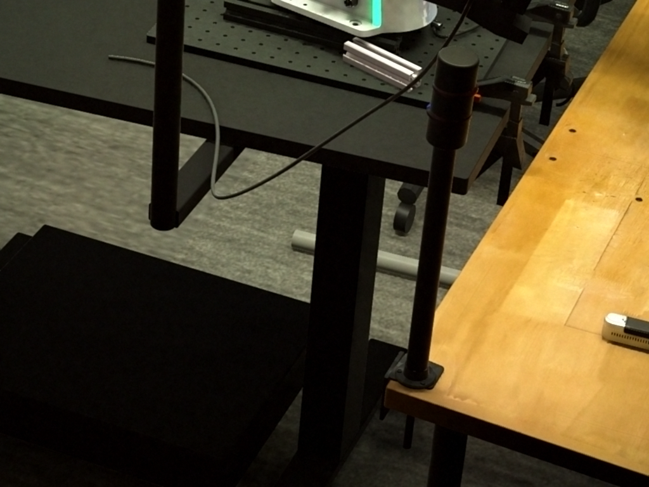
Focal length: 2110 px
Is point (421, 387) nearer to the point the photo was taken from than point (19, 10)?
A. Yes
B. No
A
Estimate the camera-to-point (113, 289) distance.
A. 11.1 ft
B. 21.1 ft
A
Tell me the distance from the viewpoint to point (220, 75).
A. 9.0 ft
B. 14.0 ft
A
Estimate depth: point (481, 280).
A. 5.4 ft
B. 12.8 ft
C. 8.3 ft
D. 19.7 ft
C
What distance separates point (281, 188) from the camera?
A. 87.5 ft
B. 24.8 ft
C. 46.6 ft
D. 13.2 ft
D
